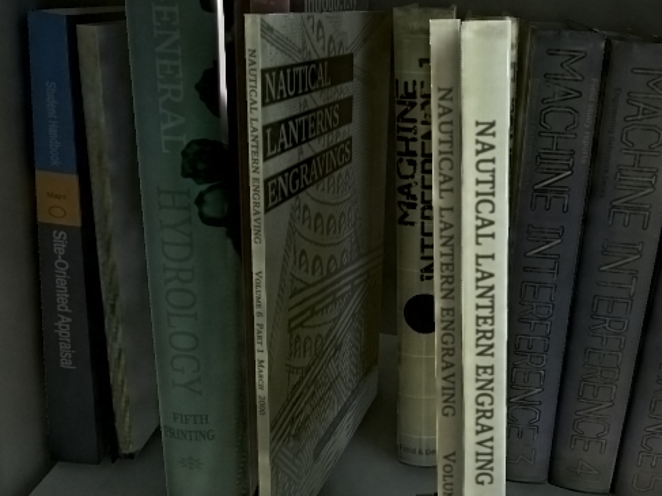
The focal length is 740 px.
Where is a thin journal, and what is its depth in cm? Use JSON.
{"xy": [295, 260], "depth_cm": 32.6}
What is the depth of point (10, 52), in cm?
31.9
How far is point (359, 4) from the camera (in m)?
0.44
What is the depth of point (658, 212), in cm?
37.8
